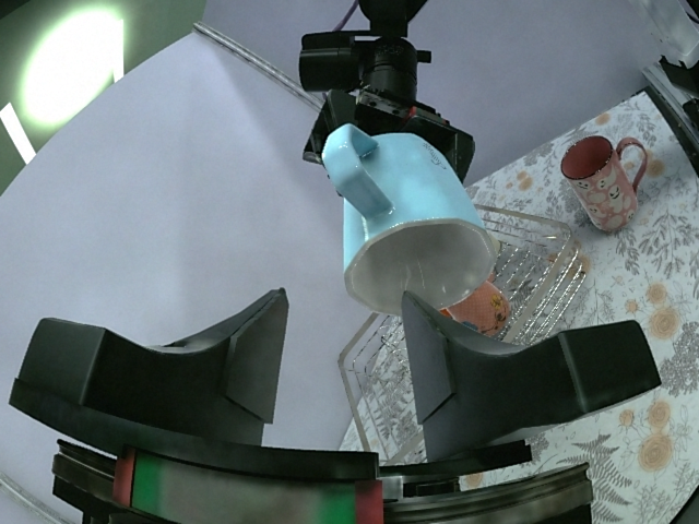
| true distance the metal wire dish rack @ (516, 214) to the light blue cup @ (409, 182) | 342 mm. |
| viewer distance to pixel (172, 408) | 51 mm. |
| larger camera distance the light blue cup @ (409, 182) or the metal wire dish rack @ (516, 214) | The metal wire dish rack. |
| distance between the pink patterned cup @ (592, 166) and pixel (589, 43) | 350 mm. |
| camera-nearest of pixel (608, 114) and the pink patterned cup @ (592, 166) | The pink patterned cup @ (592, 166). |
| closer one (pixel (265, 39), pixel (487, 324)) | Pixel (487, 324). |
